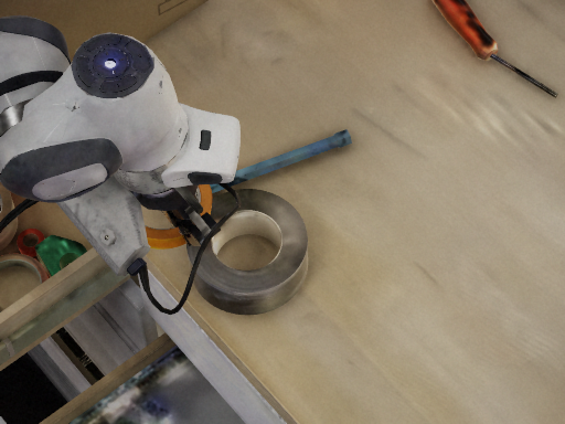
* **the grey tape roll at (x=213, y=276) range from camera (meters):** 1.84
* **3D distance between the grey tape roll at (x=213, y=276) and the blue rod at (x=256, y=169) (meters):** 0.16
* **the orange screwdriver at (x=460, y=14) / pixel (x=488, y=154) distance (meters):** 0.18
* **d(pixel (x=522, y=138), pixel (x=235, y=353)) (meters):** 0.42
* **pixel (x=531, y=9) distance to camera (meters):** 2.07
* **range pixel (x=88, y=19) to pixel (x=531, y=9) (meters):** 0.53
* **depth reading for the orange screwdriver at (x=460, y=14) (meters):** 2.04
